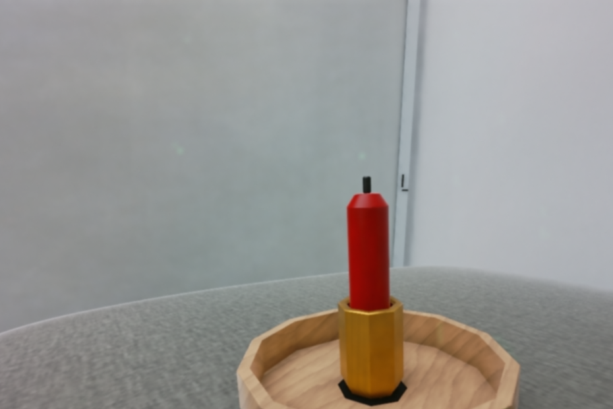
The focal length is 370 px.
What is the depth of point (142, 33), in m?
0.480
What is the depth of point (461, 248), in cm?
66.6
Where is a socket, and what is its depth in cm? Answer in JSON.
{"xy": [374, 344], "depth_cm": 8.7}
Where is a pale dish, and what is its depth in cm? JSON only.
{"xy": [298, 398], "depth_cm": 9.4}
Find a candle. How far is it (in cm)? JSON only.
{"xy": [374, 244], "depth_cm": 8.6}
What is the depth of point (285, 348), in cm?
11.6
